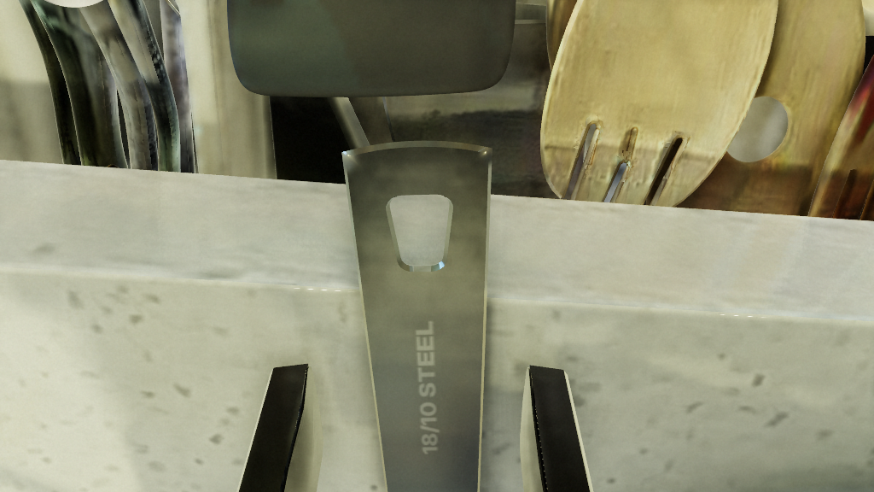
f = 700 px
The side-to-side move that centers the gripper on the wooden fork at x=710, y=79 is 0.081 m right.
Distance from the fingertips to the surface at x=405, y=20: 0.110 m.
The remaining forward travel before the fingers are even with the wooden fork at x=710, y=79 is 0.101 m.
